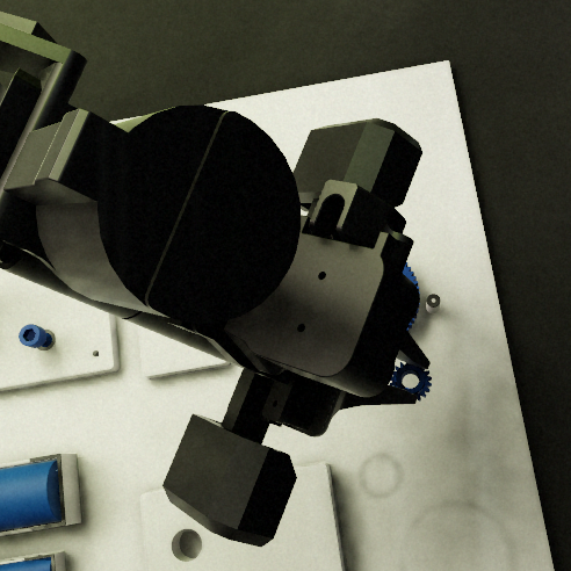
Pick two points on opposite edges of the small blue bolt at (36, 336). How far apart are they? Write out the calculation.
Physical size ≈ 2.0 cm
Edges: (19, 331), (51, 342)
Size in pixels = √((51 − 19)² + (342 − 331)²) = 34 px
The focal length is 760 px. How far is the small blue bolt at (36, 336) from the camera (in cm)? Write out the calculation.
Distance from the camera = focal length × physical size ÷ size in pixels = 760 × 2.0 ÷ 34 = 44.7 cm
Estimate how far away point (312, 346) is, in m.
0.260
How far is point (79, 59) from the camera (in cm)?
22.7
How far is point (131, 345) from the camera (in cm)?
44.8
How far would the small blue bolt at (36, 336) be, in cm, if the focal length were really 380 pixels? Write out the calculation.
Distance from the camera = focal length × physical size ÷ size in pixels = 380 × 2.0 ÷ 34 = 22.4 cm
